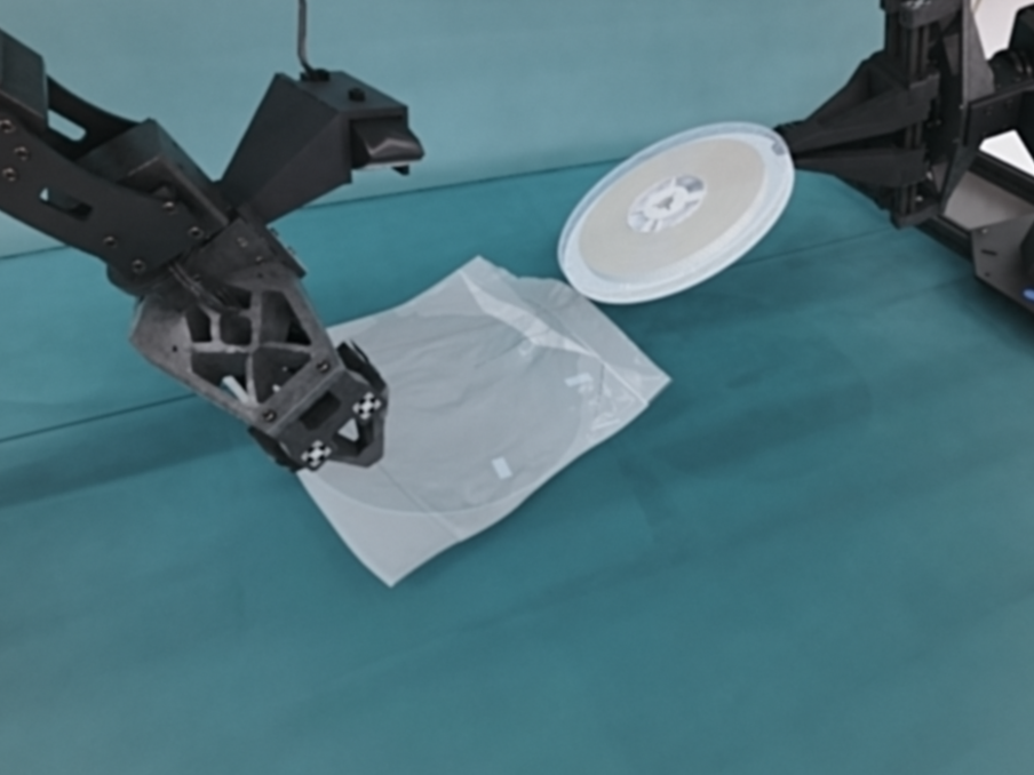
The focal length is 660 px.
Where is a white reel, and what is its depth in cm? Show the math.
Location: (742, 199)
Endpoints: (566, 276), (787, 149)
Size in pixels = √((787 - 566)² + (276 - 149)²) = 255 px
Actual size ≈ 17.5 cm
Distance from the camera = focal length × actual size / size in pixels = 660 × 17.5 / 255 = 45.3 cm
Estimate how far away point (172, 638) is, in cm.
31.8
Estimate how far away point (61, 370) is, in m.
0.444
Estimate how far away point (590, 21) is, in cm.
63.0
